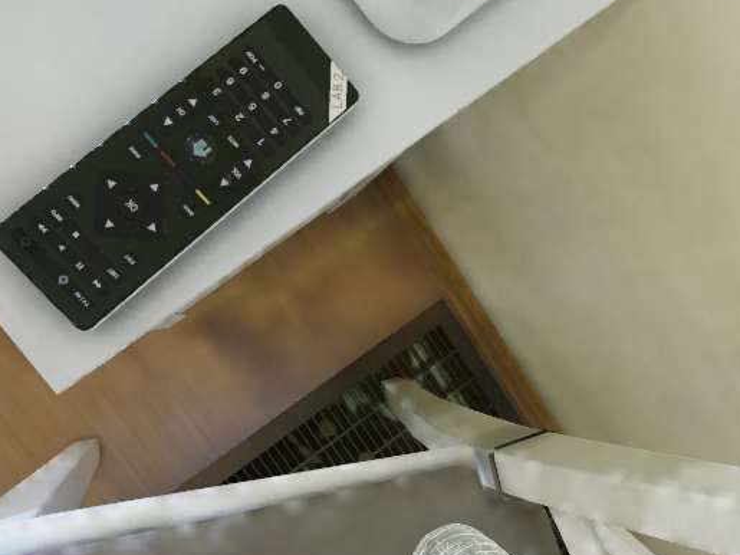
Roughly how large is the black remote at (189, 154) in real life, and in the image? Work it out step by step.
Real size ≈ 15.9 cm
Opposite edges: (35, 285), (320, 44)
Apparent size = √((320 − 35)² + (285 − 44)²) = 373 px
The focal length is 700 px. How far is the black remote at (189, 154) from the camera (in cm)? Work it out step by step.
Depth = focal length × real size ÷ apparent size = 700 × 15.9 ÷ 373 = 29.8 cm
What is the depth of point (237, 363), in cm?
94.9
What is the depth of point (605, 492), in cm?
41.9
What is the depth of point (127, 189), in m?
0.292
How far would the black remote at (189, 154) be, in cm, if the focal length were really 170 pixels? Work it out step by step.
Depth = focal length × real size ÷ apparent size = 170 × 15.9 ÷ 373 = 7.2 cm
